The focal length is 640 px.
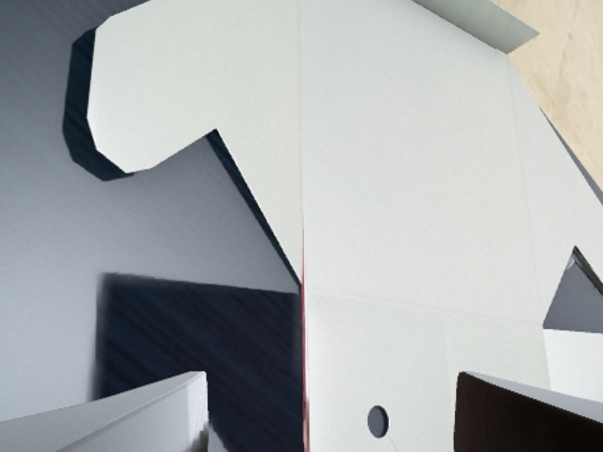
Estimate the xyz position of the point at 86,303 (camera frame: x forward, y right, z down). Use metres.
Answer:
(0.164, -0.054, 0.020)

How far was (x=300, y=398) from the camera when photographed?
0.654 ft

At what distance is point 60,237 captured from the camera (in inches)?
6.43

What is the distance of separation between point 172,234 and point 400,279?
0.092 meters

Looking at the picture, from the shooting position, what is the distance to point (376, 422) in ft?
0.711

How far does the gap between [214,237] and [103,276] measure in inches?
1.46

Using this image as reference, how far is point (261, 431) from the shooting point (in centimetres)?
18.7

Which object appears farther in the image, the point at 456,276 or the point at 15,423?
the point at 456,276

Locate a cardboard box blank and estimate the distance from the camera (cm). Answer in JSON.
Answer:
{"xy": [380, 138], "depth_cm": 25.1}

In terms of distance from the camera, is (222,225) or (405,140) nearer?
(222,225)

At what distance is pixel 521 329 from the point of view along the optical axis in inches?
11.04

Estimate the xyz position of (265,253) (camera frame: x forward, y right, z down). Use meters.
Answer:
(0.204, -0.011, 0.009)

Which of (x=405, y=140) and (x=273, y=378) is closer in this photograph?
(x=273, y=378)

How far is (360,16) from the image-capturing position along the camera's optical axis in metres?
0.262

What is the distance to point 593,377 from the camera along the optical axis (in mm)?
298

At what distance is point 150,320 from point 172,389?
3.79 inches

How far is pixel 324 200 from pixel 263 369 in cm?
6.3

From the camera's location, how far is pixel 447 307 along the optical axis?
0.826ft
